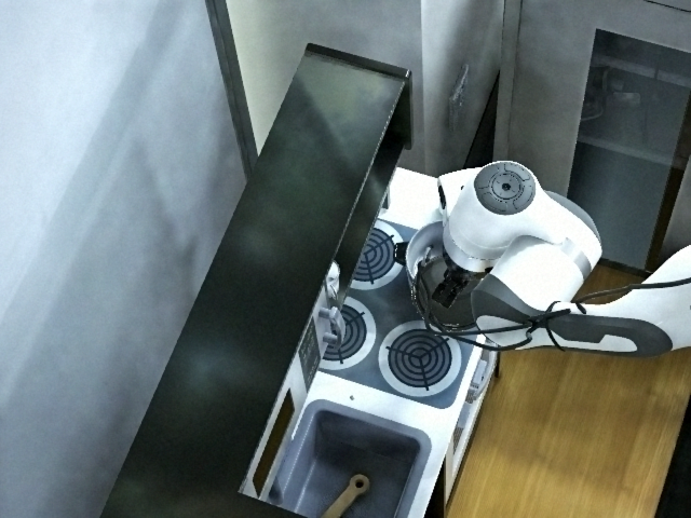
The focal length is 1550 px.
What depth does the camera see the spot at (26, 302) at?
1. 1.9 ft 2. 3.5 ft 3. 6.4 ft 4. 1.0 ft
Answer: 3
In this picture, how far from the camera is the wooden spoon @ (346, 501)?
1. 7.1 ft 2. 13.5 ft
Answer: 1
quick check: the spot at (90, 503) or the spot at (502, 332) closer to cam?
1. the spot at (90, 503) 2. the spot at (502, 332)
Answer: 2
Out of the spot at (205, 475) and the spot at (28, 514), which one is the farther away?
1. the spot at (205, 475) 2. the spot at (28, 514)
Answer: 2
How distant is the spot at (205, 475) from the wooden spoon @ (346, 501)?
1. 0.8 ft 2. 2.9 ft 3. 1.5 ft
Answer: 3
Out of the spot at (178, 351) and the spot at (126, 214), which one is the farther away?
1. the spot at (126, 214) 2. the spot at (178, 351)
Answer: 1
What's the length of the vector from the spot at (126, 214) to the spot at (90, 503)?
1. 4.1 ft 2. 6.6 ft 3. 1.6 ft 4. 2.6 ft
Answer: 3
